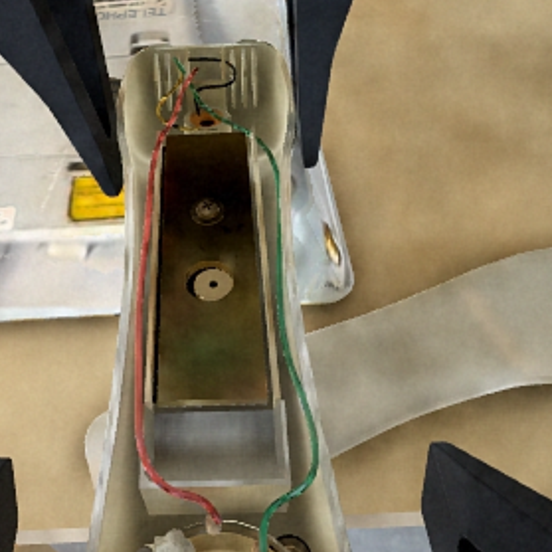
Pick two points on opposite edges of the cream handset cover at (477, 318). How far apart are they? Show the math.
True size ≈ 4.1 cm
Opposite edges: (464, 273), (499, 389)
Size in pixels = √((499 - 464)² + (389 - 273)²) = 121 px
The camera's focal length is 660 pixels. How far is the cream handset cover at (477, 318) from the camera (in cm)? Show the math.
Distance = focal length × true size / size in pixels = 660 × 4.1 / 121 = 22.4 cm
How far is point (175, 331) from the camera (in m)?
0.138
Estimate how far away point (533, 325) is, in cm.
21.4
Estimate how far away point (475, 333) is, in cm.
20.8
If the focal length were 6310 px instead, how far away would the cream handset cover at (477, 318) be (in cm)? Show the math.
Distance = focal length × true size / size in pixels = 6310 × 4.1 / 121 = 213.8 cm
